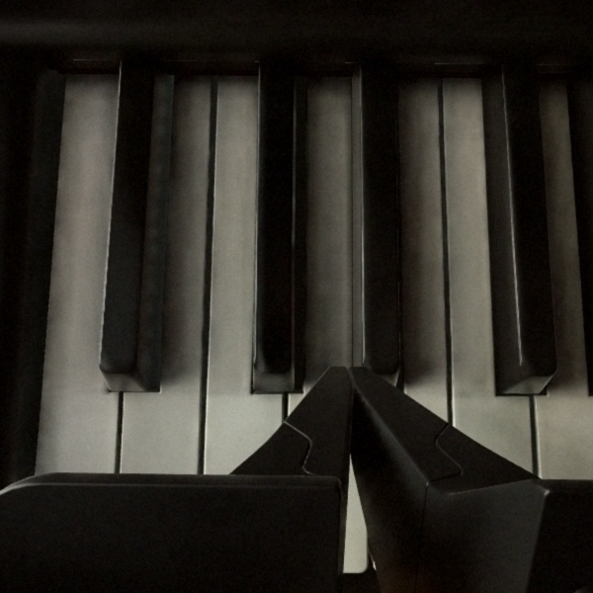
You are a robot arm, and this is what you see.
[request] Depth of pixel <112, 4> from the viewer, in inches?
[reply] 4.8
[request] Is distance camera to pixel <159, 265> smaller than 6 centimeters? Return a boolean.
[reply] False
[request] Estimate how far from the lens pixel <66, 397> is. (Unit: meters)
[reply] 0.135
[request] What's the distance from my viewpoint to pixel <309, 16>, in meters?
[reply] 0.125
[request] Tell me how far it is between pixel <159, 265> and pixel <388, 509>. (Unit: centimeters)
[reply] 9.9
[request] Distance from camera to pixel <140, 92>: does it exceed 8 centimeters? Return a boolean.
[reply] True
